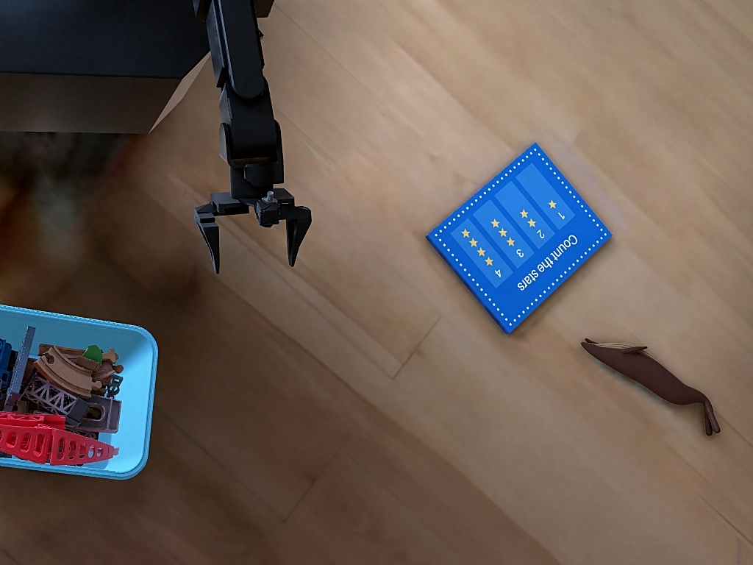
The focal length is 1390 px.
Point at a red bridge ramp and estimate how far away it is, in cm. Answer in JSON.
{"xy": [85, 447], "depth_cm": 192.9}
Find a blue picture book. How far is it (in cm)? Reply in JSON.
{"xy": [486, 240], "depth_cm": 242.6}
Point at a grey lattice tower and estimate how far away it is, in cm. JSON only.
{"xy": [70, 417], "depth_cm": 197.4}
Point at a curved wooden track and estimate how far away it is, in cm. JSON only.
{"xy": [79, 375], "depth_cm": 200.3}
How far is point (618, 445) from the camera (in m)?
2.42
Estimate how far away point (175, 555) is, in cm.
206.7
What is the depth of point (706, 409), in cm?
249.1
